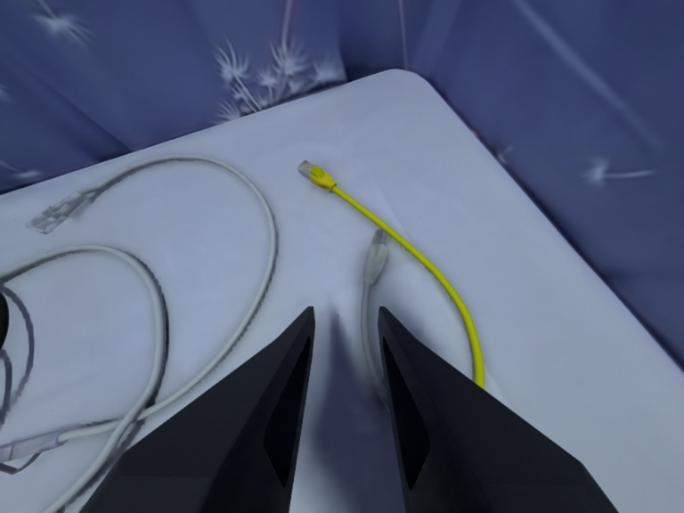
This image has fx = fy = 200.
Question: What depth would a depth sensor at the camera report for the light gray cable plug at x=373, y=256? Write numbers in words.
Answer: one hundred forty-seven millimetres

Question: From the yellow network cable at x=337, y=191, how far is pixel x=77, y=253? Write numbers in words.
Answer: two hundred twenty-eight millimetres

Question: the gray network cable at x=364, y=338 further than 300 millimetres from cam
Return a boolean.
Answer: false

Question: Any idea how far the gray network cable at x=364, y=338 is from the yellow cable plug at x=314, y=171? Write numbers in words.
Answer: one hundred forty-one millimetres

